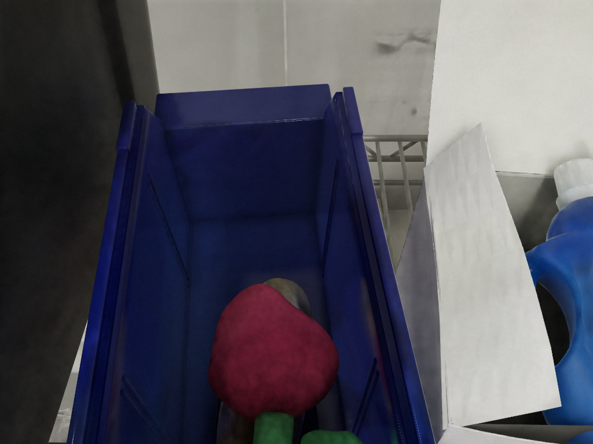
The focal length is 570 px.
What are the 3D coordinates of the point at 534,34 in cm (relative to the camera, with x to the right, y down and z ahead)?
(11.4, -9.0, 27.3)

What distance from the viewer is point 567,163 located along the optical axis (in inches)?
10.42

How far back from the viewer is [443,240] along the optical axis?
0.829 ft

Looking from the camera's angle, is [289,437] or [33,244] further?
[33,244]

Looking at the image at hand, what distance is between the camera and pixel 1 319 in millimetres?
256

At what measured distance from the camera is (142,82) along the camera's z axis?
0.430 meters

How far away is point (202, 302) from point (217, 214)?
7.5 cm

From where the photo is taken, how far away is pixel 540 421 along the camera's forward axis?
25.1cm

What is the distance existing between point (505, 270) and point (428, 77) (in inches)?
37.09

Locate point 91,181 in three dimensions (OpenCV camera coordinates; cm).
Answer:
(-12.9, -2.5, 35.7)

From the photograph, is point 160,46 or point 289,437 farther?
point 160,46

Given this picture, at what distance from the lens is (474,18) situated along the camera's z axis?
272mm

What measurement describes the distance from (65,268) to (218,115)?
0.139 metres

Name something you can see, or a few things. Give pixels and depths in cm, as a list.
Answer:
- magenta toy [280,367]: 25.7 cm

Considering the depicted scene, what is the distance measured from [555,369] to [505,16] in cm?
16.4

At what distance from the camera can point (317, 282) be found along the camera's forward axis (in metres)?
0.399

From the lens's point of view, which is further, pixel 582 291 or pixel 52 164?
pixel 52 164

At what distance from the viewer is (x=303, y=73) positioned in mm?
1080
